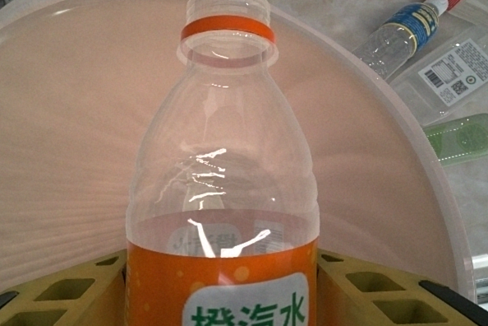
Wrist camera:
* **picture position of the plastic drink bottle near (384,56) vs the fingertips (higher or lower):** higher
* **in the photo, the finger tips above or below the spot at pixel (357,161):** below
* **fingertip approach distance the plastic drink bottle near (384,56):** 11.4 inches
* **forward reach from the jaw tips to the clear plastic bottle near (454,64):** 11.1 inches
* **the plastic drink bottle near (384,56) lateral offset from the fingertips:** 8.7 inches right
